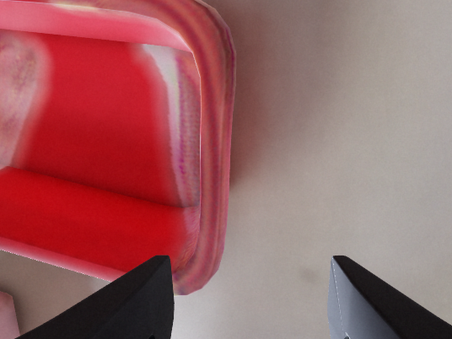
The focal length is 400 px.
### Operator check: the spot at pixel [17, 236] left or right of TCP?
Left.

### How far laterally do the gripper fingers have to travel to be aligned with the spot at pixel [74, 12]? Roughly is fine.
Left: 7 centimeters.

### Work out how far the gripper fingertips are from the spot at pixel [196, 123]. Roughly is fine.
14 centimeters.

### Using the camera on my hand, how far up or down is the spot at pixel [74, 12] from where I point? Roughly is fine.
Up: 5 centimeters.

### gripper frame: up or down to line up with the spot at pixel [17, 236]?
Down.

